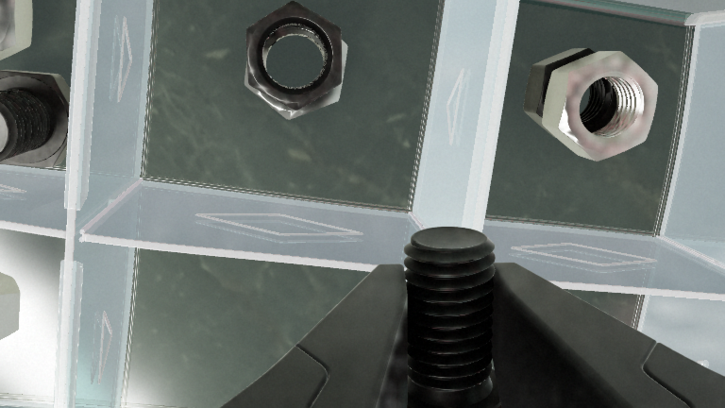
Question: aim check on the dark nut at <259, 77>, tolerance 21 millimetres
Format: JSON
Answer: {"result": false}

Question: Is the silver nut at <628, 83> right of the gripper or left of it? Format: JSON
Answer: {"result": "right"}

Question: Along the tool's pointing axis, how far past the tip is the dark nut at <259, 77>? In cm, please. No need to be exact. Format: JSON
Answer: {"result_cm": 5}

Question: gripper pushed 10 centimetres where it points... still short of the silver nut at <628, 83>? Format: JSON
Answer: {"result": false}

